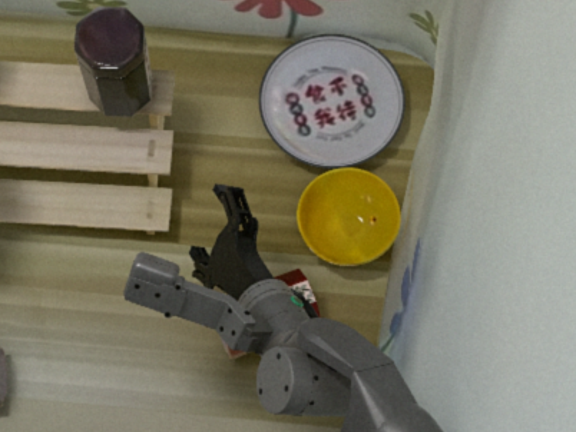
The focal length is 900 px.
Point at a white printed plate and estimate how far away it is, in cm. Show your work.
Location: (313, 96)
Edge pixels: (259, 101), (405, 101)
Span in the image = 405 - 259 = 146 px
Real span ≈ 18.0 cm
Depth = focal length * real span / span in the image = 900 * 18.0 / 146 = 111.0 cm
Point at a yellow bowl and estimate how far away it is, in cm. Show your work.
Location: (360, 225)
Edge pixels: (302, 193), (395, 240)
Span in the image = sqrt((395 - 302)^2 + (240 - 193)^2) = 104 px
Real span ≈ 12.2 cm
Depth = focal length * real span / span in the image = 900 * 12.2 / 104 = 105.6 cm
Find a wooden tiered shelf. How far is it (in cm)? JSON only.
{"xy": [129, 205], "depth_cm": 108.6}
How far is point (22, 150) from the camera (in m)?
1.06
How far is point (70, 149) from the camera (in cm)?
105.7
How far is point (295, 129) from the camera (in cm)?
113.2
